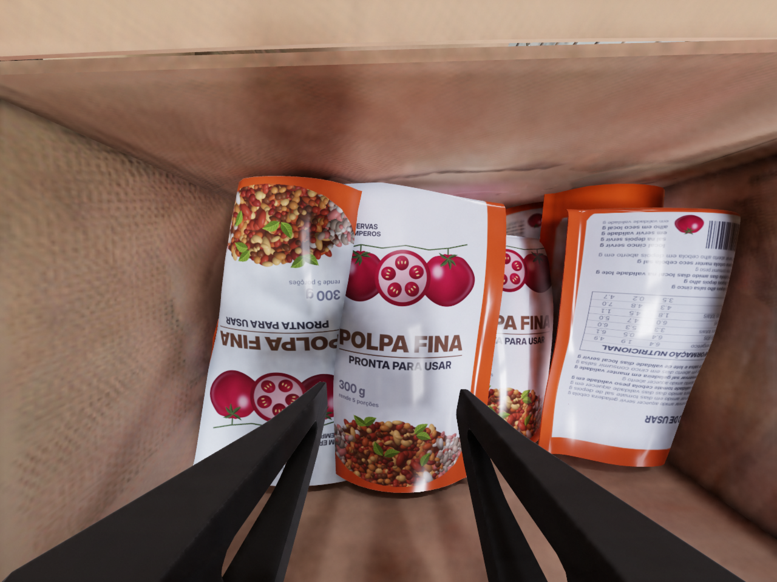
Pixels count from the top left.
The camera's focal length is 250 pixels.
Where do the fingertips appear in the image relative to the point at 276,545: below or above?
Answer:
above
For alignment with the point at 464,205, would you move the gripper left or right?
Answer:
right
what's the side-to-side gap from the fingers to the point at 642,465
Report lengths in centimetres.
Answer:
right by 15.5 centimetres
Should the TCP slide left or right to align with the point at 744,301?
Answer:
right
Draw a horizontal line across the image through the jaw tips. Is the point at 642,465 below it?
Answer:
yes
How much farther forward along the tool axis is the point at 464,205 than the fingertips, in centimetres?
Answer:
7.0 centimetres
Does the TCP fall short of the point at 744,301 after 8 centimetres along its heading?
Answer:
no
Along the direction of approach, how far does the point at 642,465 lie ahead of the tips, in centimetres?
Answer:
2.6 centimetres
